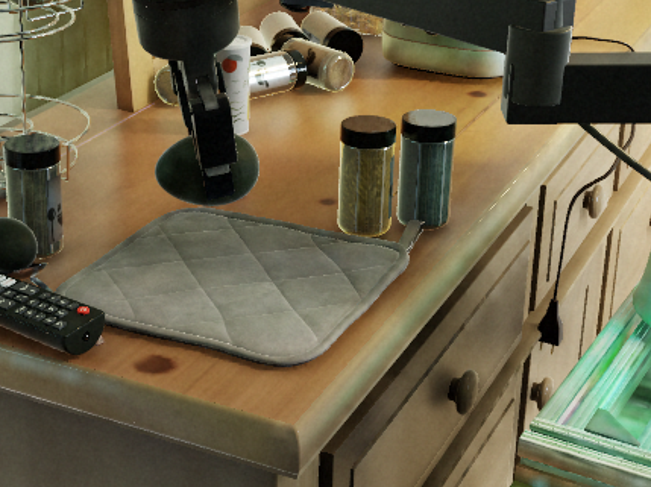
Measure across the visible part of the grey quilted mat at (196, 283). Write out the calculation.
Real size ≈ 22.9 cm
Edge pixels: (72, 276), (379, 295)
Apparent size = √((379 − 72)² + (295 − 276)²) = 308 px
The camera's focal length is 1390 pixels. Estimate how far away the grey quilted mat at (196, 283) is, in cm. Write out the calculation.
Depth = focal length × real size ÷ apparent size = 1390 × 22.9 ÷ 308 = 103.3 cm
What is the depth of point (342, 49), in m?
1.54
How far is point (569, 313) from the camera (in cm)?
173.4
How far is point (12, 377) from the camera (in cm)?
95.8
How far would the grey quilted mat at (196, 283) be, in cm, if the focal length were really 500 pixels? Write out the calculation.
Depth = focal length × real size ÷ apparent size = 500 × 22.9 ÷ 308 = 37.2 cm
